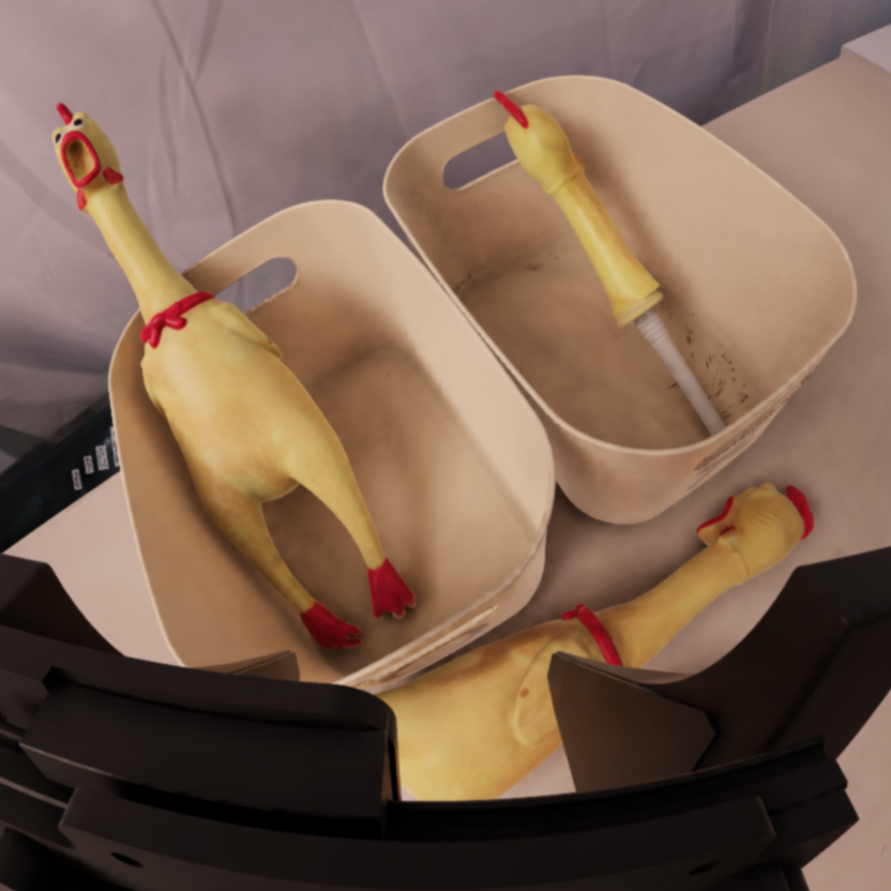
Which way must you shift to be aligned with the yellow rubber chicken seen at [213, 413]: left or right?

I'd say left.

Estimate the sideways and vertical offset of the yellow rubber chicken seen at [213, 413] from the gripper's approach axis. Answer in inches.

It's 4.3in left and 0.6in up.

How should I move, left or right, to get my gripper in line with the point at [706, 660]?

Going by the photo, right.

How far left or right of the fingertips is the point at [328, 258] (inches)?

I'd say 2.4in left.

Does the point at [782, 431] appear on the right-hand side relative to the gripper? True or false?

true

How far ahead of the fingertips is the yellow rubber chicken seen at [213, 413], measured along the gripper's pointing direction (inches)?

Roughly 5.5in ahead of the tips.

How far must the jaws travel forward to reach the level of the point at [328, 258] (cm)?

The point at [328, 258] is 23.8cm ahead.

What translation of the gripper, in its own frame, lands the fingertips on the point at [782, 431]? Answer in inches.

Move the gripper 9.3in right, 0.4in down and 6.8in forward.

